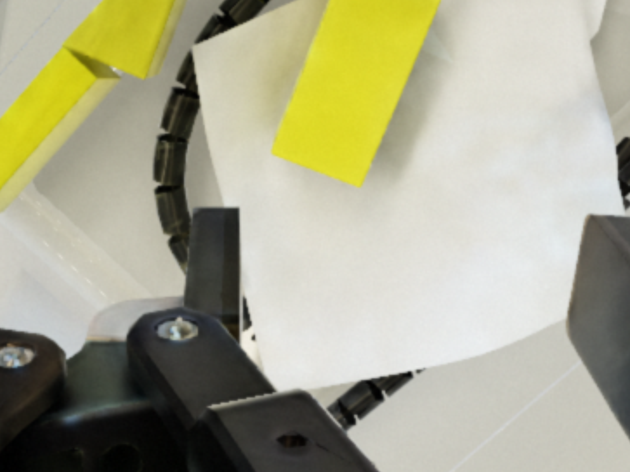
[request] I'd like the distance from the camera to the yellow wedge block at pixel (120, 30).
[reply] It's 30.1 centimetres away.
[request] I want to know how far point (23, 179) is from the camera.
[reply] The camera is 32.6 centimetres from point (23, 179).
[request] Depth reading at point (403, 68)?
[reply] Close to 31.3 centimetres.
